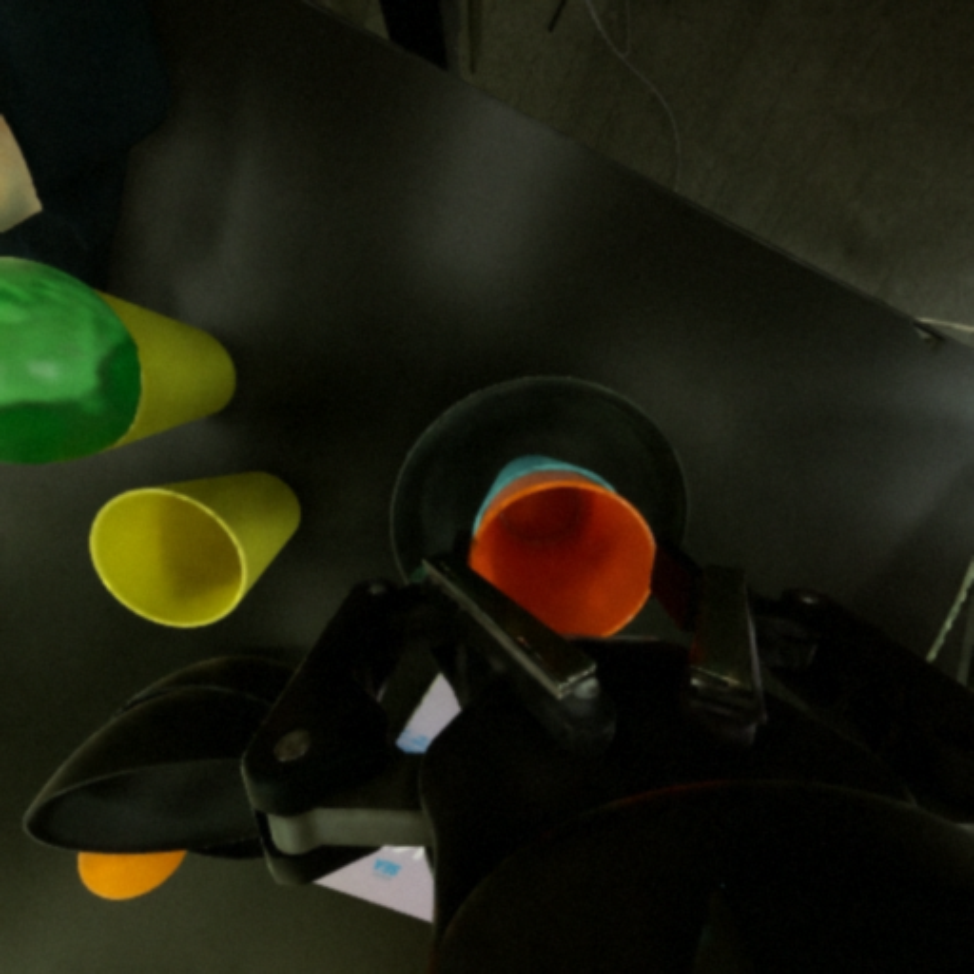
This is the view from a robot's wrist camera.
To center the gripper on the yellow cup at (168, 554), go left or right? Left.
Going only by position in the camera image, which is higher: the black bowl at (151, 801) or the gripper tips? The gripper tips.
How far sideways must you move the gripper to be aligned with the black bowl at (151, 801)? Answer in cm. 28.5 cm to the left.
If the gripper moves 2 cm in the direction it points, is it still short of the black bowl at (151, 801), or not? Yes.
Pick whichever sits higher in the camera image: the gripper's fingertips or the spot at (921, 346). The spot at (921, 346).
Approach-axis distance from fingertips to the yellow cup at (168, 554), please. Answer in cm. 4.5 cm.
